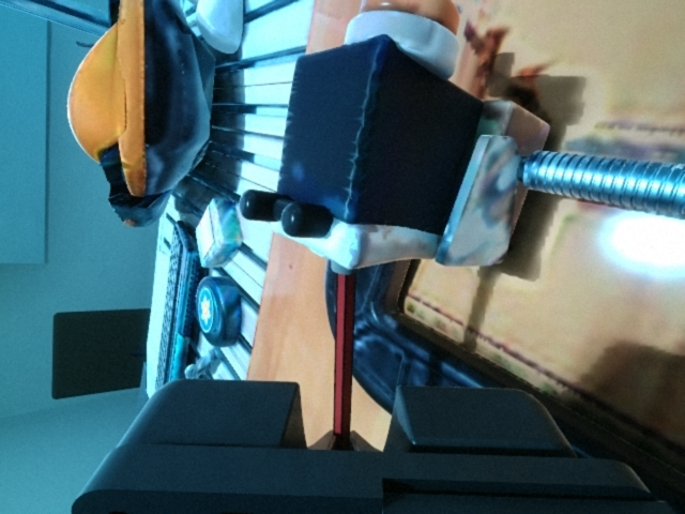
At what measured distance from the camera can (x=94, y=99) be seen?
301 mm

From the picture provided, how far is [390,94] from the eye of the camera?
9.3 centimetres

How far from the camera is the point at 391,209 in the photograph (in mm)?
103

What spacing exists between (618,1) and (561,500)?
0.156m

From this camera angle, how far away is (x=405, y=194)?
0.106 meters

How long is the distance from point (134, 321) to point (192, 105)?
1.450 meters

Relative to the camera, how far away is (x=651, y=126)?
0.112 meters

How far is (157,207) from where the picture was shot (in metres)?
0.381

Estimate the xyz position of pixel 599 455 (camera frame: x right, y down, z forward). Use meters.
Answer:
(0.078, 0.060, 0.107)

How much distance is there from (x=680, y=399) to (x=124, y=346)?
1.763 metres

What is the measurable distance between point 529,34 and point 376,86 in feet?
0.315

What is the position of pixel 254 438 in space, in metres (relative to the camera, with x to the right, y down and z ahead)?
(-0.010, 0.021, 0.041)

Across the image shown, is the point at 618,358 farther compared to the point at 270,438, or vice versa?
the point at 618,358

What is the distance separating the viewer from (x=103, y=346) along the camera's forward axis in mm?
1457

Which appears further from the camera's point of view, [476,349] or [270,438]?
[476,349]

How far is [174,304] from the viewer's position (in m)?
0.468

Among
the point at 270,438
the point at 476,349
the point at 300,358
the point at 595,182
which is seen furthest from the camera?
the point at 300,358
